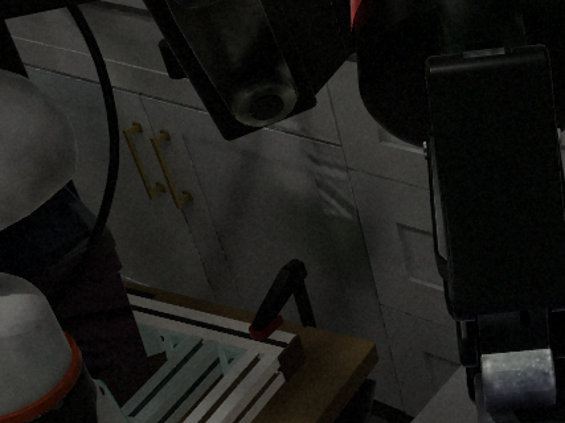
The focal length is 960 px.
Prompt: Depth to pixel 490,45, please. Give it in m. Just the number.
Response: 0.242

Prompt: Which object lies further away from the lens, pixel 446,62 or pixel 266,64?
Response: pixel 266,64

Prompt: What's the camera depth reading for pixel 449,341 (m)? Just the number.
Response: 1.563

